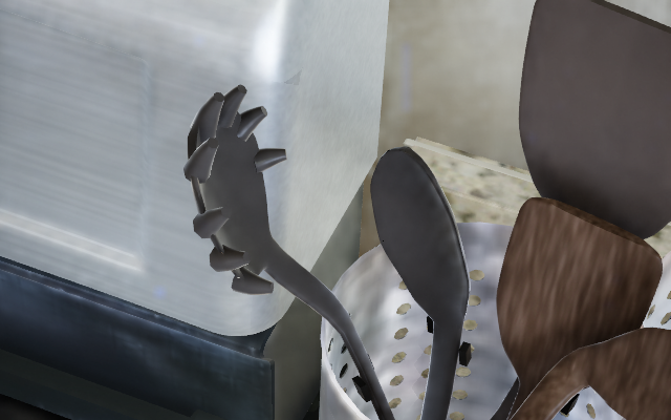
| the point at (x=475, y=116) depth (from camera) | 810 millimetres |
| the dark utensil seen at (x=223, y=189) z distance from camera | 580 millimetres |
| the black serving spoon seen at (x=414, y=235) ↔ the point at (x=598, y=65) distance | 106 millimetres |
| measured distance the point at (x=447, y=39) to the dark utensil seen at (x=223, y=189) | 237 millimetres |
